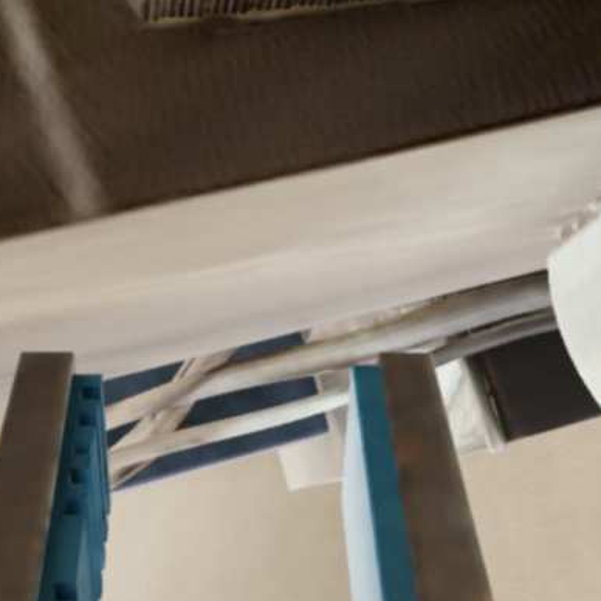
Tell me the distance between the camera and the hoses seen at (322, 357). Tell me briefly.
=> That's 28.1 inches.
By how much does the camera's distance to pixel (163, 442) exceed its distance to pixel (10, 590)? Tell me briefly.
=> Roughly 23.0 inches farther from the camera.
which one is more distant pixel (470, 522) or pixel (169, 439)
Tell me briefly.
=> Pixel (169, 439) is further away.
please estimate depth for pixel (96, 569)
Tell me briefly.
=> The camera is 5.2 inches from pixel (96, 569).
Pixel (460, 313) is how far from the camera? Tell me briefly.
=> It's 27.6 inches away.
